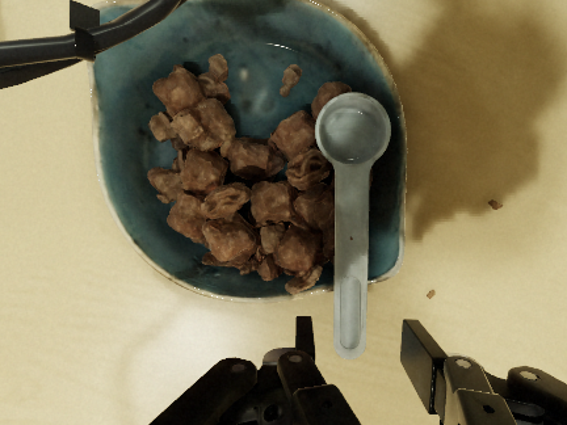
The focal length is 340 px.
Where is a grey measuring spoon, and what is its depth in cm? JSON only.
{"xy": [348, 141], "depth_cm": 20.3}
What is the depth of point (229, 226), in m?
0.202
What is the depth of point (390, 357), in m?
0.244
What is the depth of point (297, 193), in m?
0.220
